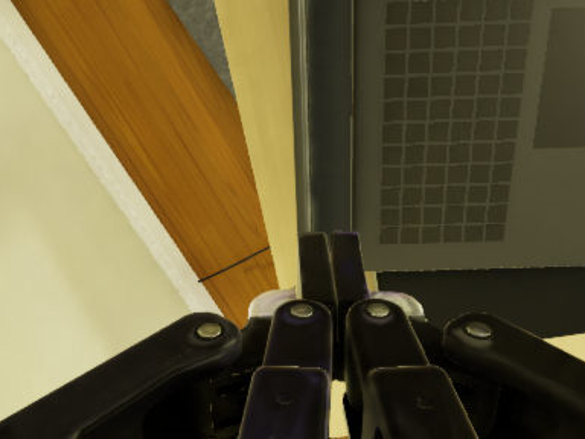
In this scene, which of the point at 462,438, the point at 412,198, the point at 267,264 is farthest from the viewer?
the point at 267,264

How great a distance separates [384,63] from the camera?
451mm

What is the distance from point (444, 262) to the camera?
1.720 feet

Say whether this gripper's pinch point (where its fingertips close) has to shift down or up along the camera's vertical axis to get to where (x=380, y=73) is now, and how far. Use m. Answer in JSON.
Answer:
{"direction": "up", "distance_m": 0.128}

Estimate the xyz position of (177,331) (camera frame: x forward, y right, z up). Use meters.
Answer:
(0.109, -0.022, -0.021)

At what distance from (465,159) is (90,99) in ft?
3.98

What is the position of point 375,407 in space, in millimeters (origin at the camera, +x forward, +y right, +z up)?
(91, 13, -30)

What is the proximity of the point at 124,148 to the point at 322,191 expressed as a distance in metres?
1.32

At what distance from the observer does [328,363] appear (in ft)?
0.33

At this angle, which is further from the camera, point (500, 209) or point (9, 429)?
point (500, 209)

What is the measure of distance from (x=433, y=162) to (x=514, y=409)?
0.39 m

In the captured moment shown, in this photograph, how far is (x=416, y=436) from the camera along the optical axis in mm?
80

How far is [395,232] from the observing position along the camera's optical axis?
0.51 metres

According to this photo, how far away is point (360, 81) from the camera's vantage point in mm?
457

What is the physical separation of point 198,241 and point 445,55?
1.26m

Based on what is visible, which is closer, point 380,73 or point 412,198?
point 380,73

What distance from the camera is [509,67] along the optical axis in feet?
1.48

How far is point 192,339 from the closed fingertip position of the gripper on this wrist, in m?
0.06

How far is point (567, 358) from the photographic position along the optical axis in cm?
10.1

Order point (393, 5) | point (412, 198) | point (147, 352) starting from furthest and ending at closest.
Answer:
point (412, 198) > point (393, 5) > point (147, 352)

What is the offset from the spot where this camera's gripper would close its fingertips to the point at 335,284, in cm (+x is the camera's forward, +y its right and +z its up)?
(-3.0, 0.0, -0.2)

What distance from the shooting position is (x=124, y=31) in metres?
1.40

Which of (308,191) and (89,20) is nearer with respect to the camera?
(308,191)

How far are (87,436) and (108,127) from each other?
1.50 m

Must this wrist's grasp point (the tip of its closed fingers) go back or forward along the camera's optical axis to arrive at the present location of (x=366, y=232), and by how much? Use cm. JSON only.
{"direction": "forward", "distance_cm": 35.2}

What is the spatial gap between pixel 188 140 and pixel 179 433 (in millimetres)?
1441

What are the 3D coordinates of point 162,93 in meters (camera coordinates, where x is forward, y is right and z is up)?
(1.460, -0.332, 0.320)
